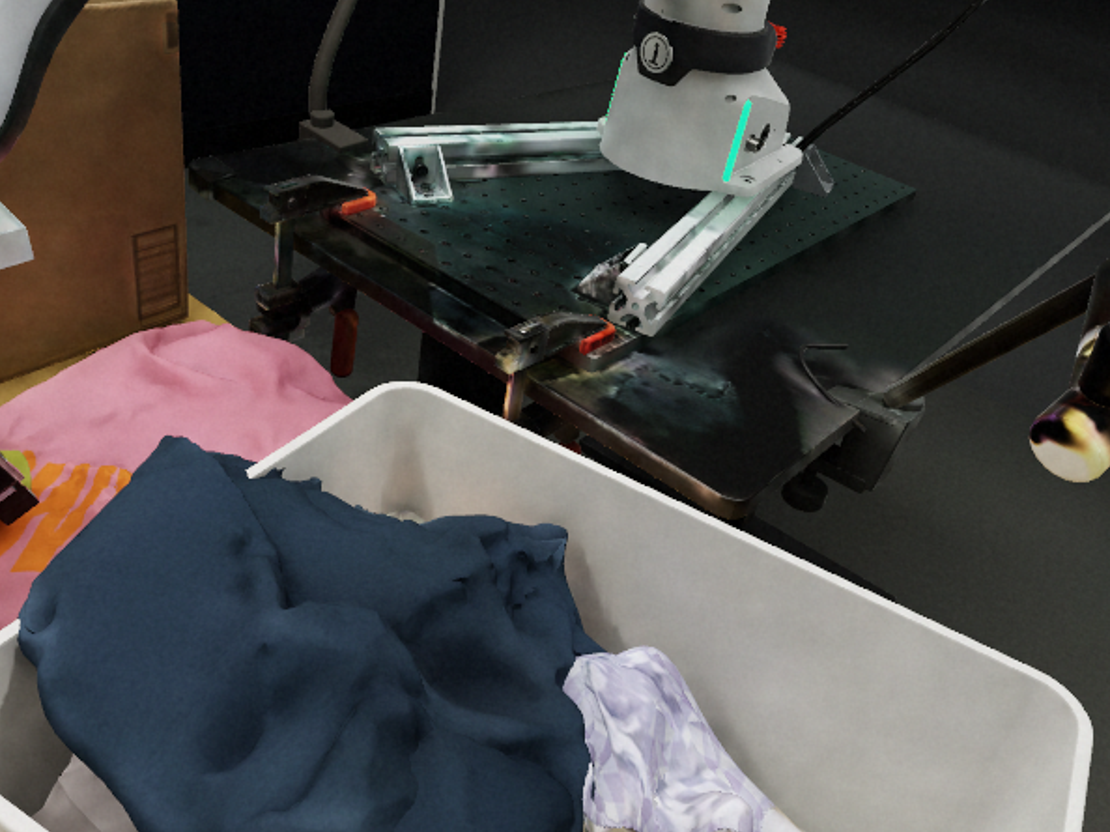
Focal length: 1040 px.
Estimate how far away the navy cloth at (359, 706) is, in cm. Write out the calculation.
True size ≈ 22.4 cm
Edge pixels: (18, 625), (591, 761)
Size in pixels = √((591 − 18)² + (761 − 625)²) = 589 px
Distance from the camera = focal length × true size / size in pixels = 1040 × 22.4 / 589 = 39.6 cm
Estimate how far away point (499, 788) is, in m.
0.376
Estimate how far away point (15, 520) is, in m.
0.623
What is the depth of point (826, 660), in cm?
51.3
